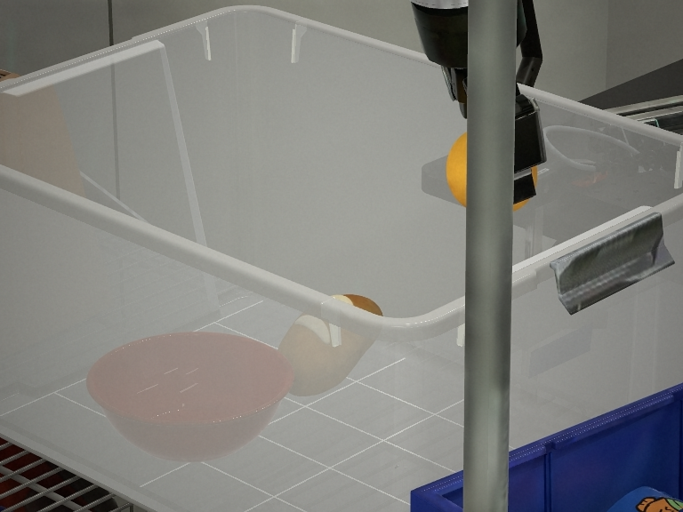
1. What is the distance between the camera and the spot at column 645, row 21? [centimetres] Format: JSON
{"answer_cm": 385}
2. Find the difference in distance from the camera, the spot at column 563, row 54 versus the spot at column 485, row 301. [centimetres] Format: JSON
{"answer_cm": 231}
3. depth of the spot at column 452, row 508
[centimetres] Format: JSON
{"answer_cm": 174}
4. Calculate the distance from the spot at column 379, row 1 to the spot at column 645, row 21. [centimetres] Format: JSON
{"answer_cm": 56}
